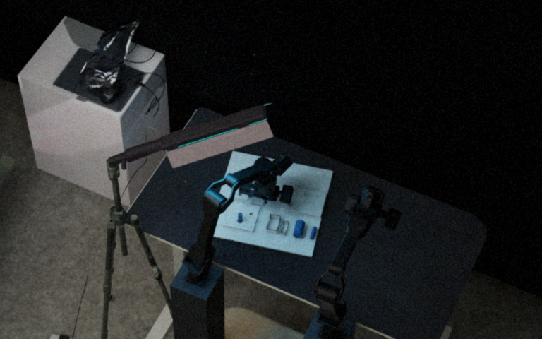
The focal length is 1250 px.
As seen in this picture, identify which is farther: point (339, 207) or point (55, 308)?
point (55, 308)

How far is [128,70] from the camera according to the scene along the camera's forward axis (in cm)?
519.8

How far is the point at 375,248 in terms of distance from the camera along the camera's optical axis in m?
4.449

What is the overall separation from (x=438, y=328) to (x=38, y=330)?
5.932ft

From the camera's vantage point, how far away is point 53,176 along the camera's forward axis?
5.672 metres

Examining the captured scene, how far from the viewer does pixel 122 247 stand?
14.748 feet

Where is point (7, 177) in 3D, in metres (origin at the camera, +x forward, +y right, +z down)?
(5.664, -1.190, 0.037)

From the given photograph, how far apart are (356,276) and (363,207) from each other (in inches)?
17.66

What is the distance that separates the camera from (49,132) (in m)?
5.405

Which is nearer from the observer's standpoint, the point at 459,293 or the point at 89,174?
the point at 459,293

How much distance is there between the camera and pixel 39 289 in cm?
532.7

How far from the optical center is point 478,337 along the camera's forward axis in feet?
17.195

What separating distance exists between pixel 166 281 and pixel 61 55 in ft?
3.454

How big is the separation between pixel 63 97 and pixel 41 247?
0.719 meters

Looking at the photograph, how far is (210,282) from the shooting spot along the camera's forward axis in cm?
435.5

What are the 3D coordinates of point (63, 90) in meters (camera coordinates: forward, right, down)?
(5.132, -0.851, -0.325)

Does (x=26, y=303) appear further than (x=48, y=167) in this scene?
No
